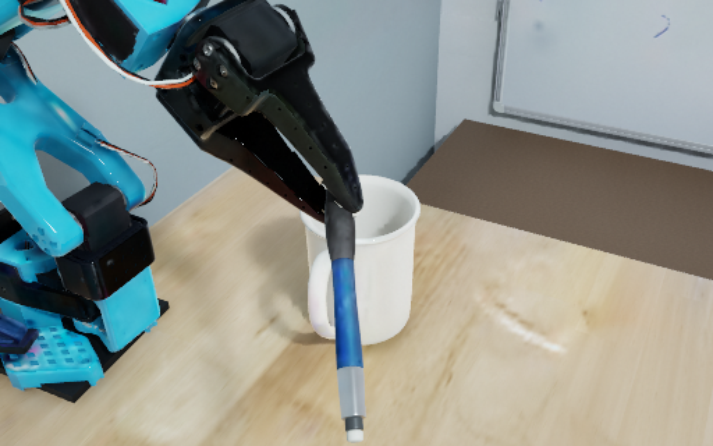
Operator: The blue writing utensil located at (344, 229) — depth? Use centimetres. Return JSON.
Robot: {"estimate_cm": 30.9}
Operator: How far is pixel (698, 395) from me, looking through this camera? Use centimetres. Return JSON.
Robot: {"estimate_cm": 46.4}
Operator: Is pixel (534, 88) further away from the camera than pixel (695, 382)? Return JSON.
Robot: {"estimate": true}
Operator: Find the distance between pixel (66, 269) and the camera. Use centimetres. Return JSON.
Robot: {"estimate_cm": 43.1}
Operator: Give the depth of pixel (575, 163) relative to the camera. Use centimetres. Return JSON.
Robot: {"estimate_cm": 134.0}
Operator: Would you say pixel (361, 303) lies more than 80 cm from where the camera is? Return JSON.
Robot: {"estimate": false}
